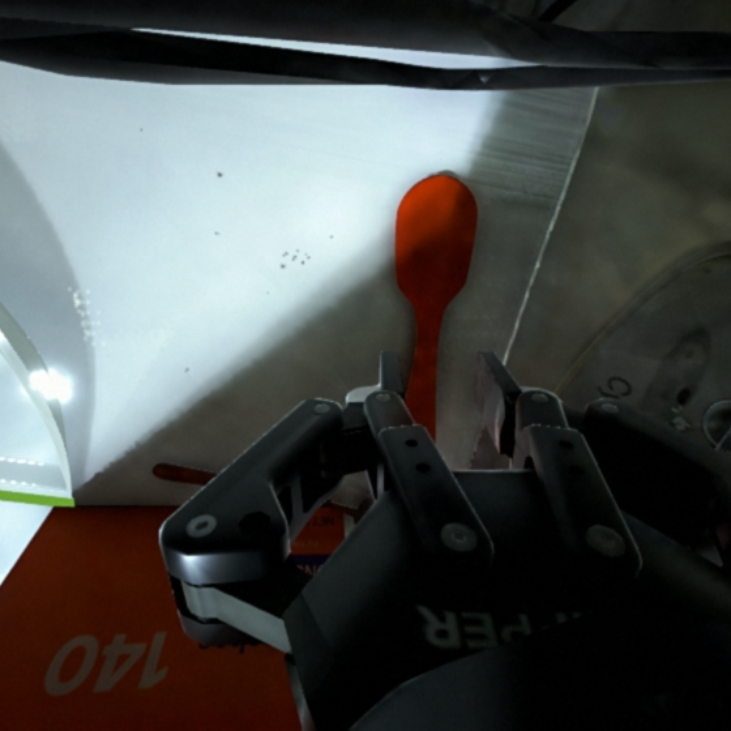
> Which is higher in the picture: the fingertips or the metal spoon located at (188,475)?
the fingertips
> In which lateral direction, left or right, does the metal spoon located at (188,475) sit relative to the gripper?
left
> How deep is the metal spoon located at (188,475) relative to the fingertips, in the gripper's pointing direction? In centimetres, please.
2.9
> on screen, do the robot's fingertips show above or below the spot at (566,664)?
above
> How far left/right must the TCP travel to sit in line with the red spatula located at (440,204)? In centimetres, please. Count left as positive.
-0.3
